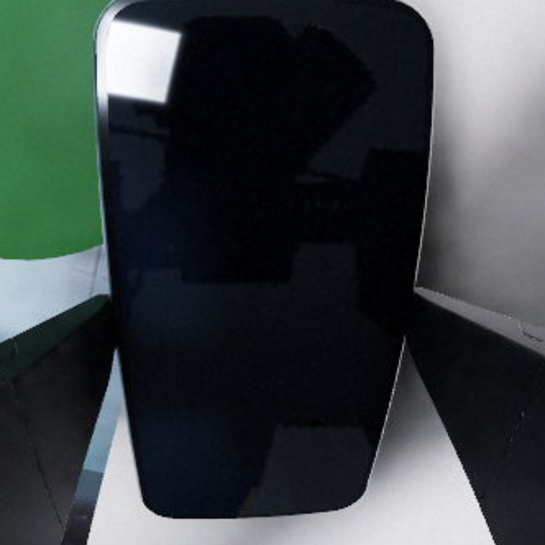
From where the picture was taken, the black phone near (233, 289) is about 0.100 metres away.
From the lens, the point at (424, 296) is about 0.105 metres away.
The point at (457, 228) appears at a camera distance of 0.117 metres.
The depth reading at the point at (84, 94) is 0.368 metres.
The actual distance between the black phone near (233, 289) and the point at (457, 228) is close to 0.064 metres.
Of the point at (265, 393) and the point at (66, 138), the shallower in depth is the point at (265, 393).
